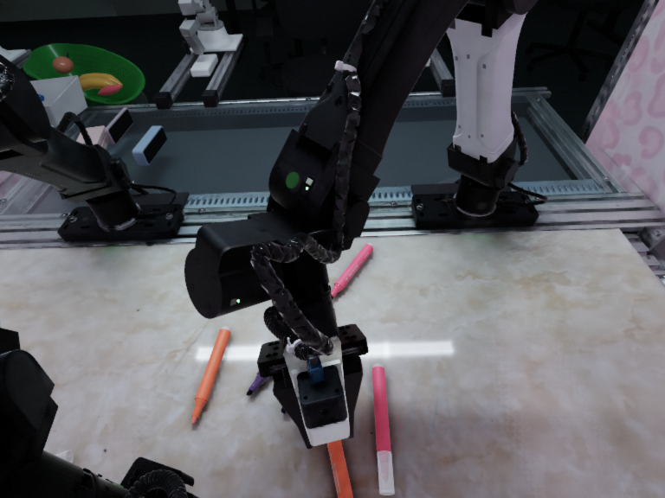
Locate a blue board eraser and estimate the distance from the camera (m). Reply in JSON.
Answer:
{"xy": [149, 147], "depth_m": 0.789}

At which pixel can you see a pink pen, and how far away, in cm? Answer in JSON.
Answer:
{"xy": [364, 252], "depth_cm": 57.9}

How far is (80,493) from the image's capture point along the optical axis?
225 mm

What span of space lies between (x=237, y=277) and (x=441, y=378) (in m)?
0.298

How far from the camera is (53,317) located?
538 mm

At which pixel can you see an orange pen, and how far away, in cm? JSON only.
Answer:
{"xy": [222, 340], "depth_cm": 48.4}

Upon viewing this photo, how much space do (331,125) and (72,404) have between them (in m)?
0.449

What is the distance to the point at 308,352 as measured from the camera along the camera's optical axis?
0.858 feet

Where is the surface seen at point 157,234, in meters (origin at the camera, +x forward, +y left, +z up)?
(0.630, 0.296, 0.024)

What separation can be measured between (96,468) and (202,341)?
0.553 feet

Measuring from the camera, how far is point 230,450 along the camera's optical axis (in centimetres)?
40.6

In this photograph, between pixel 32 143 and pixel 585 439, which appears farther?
pixel 585 439

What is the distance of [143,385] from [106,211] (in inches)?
11.69

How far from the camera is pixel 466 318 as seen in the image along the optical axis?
20.03 inches

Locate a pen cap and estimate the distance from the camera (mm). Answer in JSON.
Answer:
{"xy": [385, 469], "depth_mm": 374}

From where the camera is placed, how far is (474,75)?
1.312 feet

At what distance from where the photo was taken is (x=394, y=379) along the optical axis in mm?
453

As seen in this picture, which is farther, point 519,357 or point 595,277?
point 595,277

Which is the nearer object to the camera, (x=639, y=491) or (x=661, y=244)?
(x=639, y=491)

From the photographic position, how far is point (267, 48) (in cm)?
172.7

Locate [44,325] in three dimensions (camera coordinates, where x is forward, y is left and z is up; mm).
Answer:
(529, 408, -109)
